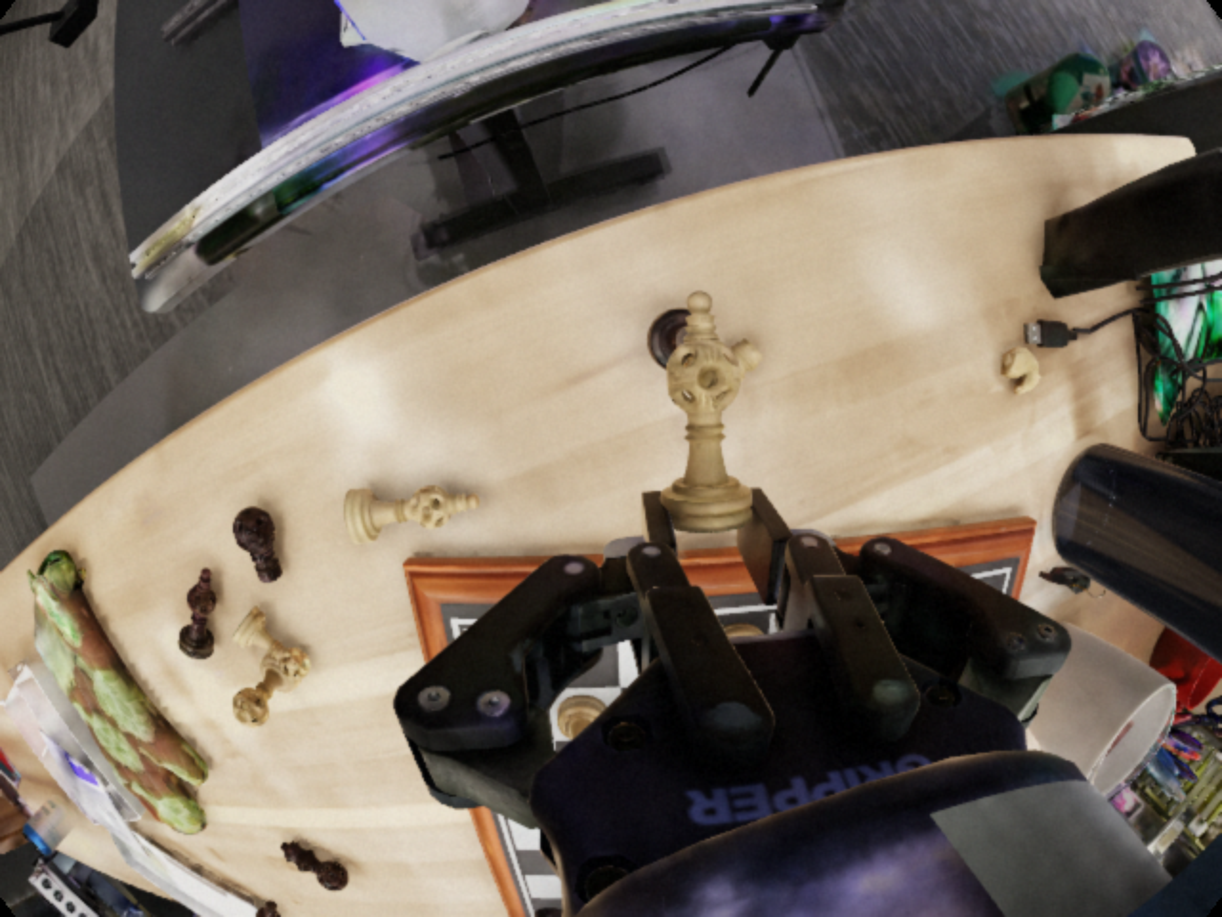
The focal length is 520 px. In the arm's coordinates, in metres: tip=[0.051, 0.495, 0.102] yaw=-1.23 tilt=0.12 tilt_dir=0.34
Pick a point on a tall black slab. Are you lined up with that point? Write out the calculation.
Tall black slab: at (1117, 249)
Spot straight below the gripper: (668, 456)
Error right in the picture ~ 0.237 m
Error up in the picture ~ 0.119 m
Picture right, in the arm's axes = (cos(yaw), sin(yaw)) = (cos(-1.23), sin(-1.23)) = (0.334, -0.942)
Picture up, in the arm's axes = (-sin(yaw), cos(yaw)) = (0.942, 0.334)
Move = error right * picture right + error up * picture up = 0.237 * (0.334, -0.942) + 0.119 * (0.942, 0.334) = (0.191, -0.184) m
Target = tip + move = (0.051, 0.495) + (0.191, -0.184) = (0.242, 0.311) m
Distance to move = sqrt(0.191**2 + (-0.184)**2) = 0.265 m
Lined up (within 0.02 m)? 0.265 >= 0.02, so no
